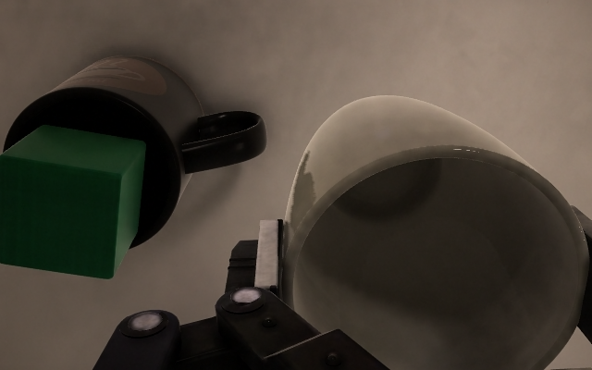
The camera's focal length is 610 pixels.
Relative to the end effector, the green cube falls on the left.
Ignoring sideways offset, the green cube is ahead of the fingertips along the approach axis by 8 centimetres.
